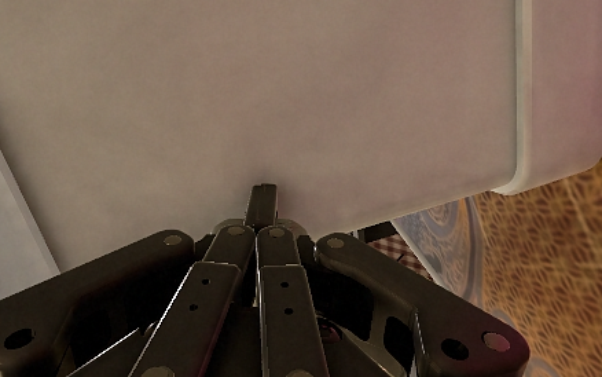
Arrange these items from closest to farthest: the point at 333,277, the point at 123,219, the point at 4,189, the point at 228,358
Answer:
the point at 228,358
the point at 333,277
the point at 4,189
the point at 123,219

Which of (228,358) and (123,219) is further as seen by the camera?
(123,219)

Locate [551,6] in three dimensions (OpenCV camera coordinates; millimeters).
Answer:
(108, -79, 169)

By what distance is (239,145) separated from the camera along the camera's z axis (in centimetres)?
16.3

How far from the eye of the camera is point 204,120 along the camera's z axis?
15.6 cm

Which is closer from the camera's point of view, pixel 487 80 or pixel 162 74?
pixel 162 74

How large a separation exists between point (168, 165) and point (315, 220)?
70 mm

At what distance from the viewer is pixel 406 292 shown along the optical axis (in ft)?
0.328

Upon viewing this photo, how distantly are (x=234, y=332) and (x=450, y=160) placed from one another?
0.459ft

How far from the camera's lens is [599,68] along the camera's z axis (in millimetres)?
186

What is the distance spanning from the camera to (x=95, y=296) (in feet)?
0.322

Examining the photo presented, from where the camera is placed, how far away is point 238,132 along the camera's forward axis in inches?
6.34

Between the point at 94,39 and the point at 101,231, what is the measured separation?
0.251ft

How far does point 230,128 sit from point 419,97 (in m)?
0.085

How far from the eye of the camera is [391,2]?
158 millimetres

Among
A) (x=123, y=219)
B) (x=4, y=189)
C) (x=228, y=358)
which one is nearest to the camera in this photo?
(x=228, y=358)

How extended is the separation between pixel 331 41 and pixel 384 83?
30mm

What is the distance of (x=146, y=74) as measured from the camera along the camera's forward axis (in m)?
0.145

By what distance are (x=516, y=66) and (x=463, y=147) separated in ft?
0.141

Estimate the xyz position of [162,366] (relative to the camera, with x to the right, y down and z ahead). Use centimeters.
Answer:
(-2.6, 3.3, 7.3)

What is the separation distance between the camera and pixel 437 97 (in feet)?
0.580

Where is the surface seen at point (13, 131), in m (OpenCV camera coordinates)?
(-0.107, -0.021, 0.141)
